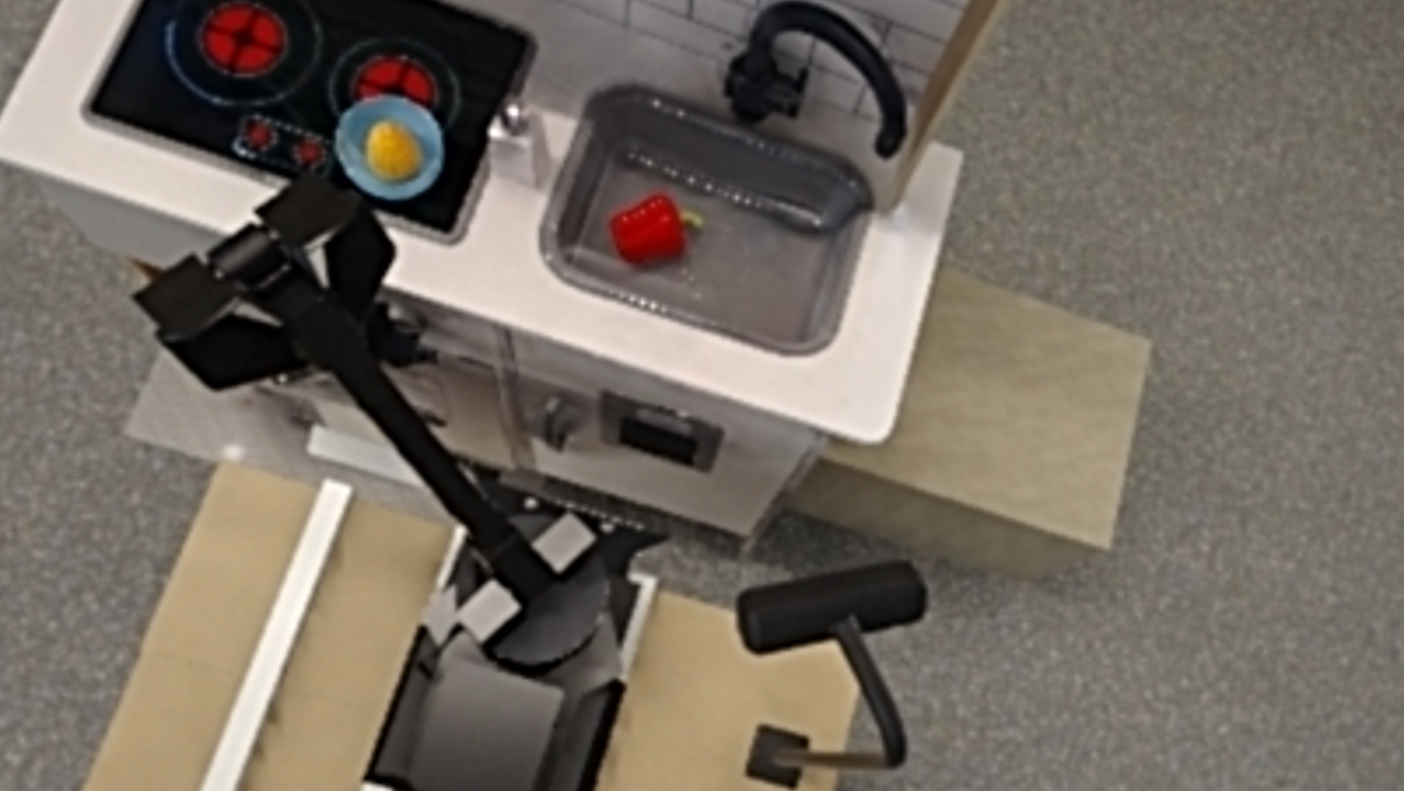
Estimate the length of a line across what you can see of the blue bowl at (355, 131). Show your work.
Real size ≈ 8.5 cm
Opposite edges: (352, 108), (428, 185)
Size in the image = √((428 − 352)² + (185 − 108)²) = 108 px
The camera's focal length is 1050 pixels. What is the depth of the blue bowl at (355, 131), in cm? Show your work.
Depth = focal length × real size / size in the image = 1050 × 8.5 / 108 = 82.6 cm
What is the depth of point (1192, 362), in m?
1.615
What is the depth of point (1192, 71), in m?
1.720
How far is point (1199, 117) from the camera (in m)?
1.705
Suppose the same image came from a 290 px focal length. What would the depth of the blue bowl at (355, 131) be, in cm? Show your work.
Depth = focal length × real size / size in the image = 290 × 8.5 / 108 = 22.8 cm
